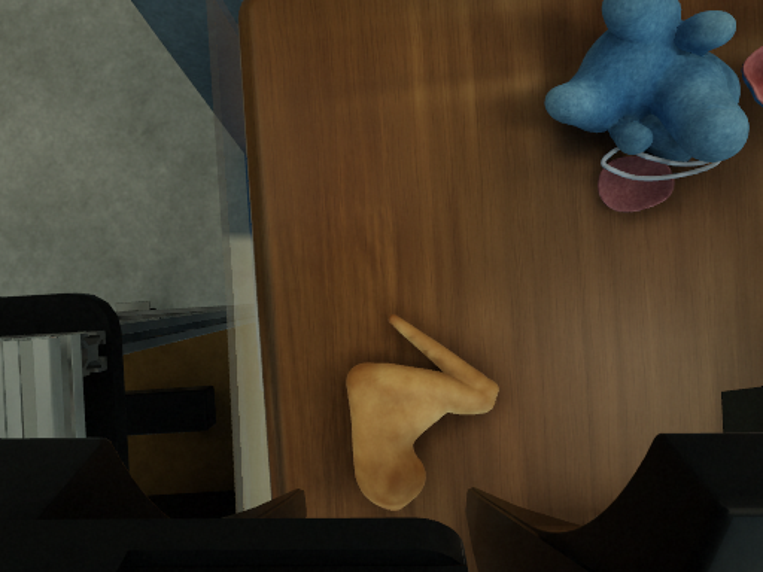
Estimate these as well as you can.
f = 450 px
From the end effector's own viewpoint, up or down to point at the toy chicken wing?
Direction: up.

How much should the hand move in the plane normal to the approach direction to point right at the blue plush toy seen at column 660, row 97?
The gripper should go 9.6 centimeters to the right and 12.4 centimeters up.

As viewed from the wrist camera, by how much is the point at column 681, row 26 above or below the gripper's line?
It's 14.6 centimeters up.

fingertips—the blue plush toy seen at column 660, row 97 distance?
Roughly 16.9 centimeters.

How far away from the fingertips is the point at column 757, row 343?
Looks like 16.3 centimeters.

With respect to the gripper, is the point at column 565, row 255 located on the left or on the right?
Looks like right.

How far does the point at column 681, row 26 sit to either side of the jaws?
9.8 centimeters to the right, more or less.

